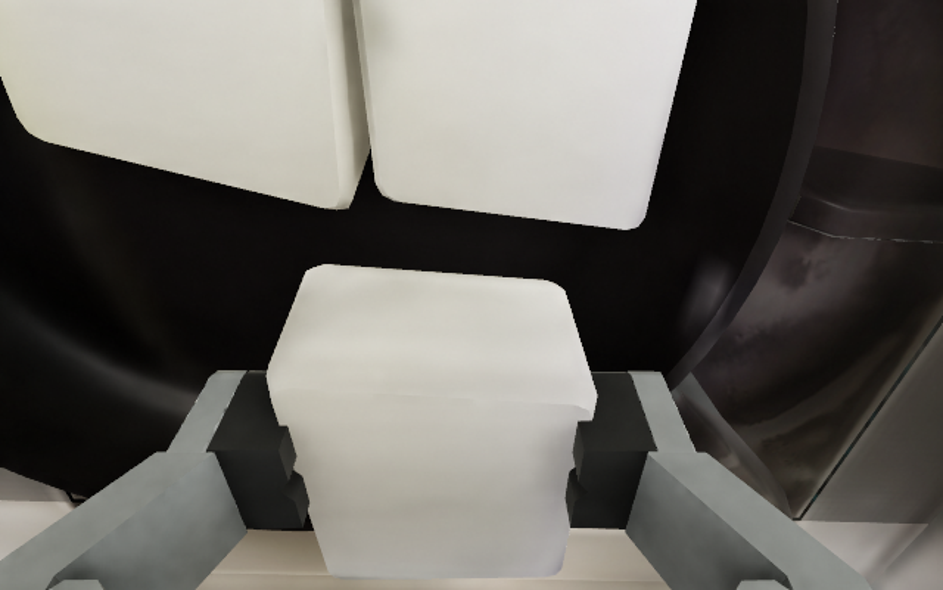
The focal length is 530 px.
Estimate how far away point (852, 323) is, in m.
0.174
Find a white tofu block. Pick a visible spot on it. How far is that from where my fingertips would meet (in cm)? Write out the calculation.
Where the fingertips would meet: pixel (440, 393), depth: about 9.0 cm
White tofu block: pixel (391, 362), depth: about 7.2 cm
Ahead = object depth - fingertip depth = 7.2 - 9.0 = -1.8 cm
Right of the fingertips: about -0.6 cm
Down from the fingertips: about -0.7 cm
Total distance = sqrt(ahead^2 + right^2 + down^2) = sqrt((-1.8)^2 + (-0.6)^2 + (-0.7)^2) = 2.0 cm
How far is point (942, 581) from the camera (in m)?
0.230
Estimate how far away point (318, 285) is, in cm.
8.5
